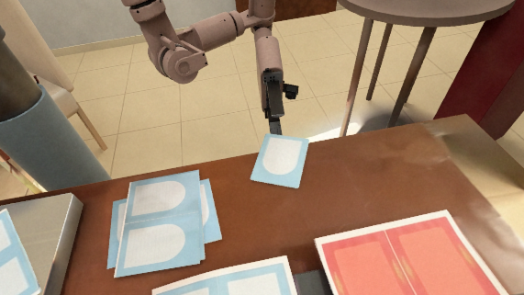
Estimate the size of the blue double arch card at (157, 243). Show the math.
Physical size ≈ 13.6 cm
Endpoints: (120, 250), (199, 237)
Apparent size = √((199 - 120)² + (250 - 237)²) = 80 px
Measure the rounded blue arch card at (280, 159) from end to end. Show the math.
Physical size ≈ 9.8 cm
Endpoints: (258, 154), (303, 164)
Apparent size = √((303 - 258)² + (164 - 154)²) = 46 px
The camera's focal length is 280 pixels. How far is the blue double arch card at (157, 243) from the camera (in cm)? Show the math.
Depth = focal length · physical size / apparent size = 280 · 13.6 / 80 = 47.6 cm
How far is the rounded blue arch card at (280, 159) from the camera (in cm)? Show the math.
Depth = focal length · physical size / apparent size = 280 · 9.8 / 46 = 59.7 cm
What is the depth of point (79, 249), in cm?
49.7
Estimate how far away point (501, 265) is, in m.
0.417
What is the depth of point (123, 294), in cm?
44.0
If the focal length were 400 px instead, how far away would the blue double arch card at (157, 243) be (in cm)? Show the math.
Depth = focal length · physical size / apparent size = 400 · 13.6 / 80 = 68.0 cm
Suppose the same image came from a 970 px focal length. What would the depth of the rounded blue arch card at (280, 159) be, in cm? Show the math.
Depth = focal length · physical size / apparent size = 970 · 9.8 / 46 = 206.7 cm
